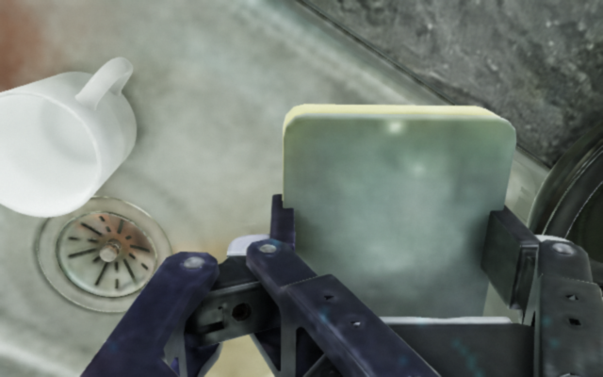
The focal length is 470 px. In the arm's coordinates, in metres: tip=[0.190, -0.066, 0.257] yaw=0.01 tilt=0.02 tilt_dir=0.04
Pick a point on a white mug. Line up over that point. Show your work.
White mug: pixel (51, 152)
Going straight down, the gripper lands at: (328, 100)
Offset right in the picture: about -0.207 m
Offset up in the picture: about -0.037 m
Picture right, in the arm's axes = (cos(yaw), sin(yaw)) = (cos(0.01), sin(0.01)) = (1.000, 0.010)
Picture up, in the arm's axes = (-sin(yaw), cos(yaw)) = (-0.010, 1.000)
Move = offset right * picture right + offset up * picture up = -0.207 * (1.000, 0.010) + (-0.037) * (-0.010, 1.000) = (-0.207, -0.039) m
Goal = tip + move = (0.190, -0.066) + (-0.207, -0.039) = (-0.017, -0.105) m
Distance to move = sqrt((-0.207)^2 + (-0.039)^2) = 0.211 m
Lined up before moving (within 0.02 m)? 0.211 >= 0.02, so no
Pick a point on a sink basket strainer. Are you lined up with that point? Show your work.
Sink basket strainer: pixel (103, 254)
Going straight down, the gripper lands at: (328, 100)
Offset right in the picture: about -0.192 m
Offset up in the picture: about -0.140 m
Picture right, in the arm's axes = (cos(yaw), sin(yaw)) = (cos(0.01), sin(0.01)) = (1.000, 0.010)
Picture up, in the arm's axes = (-sin(yaw), cos(yaw)) = (-0.010, 1.000)
Move = offset right * picture right + offset up * picture up = -0.192 * (1.000, 0.010) + (-0.140) * (-0.010, 1.000) = (-0.191, -0.142) m
Goal = tip + move = (0.190, -0.066) + (-0.191, -0.142) = (-0.001, -0.208) m
Distance to move = sqrt((-0.191)^2 + (-0.142)^2) = 0.238 m
Lined up (within 0.02 m)? 0.238 >= 0.02, so no
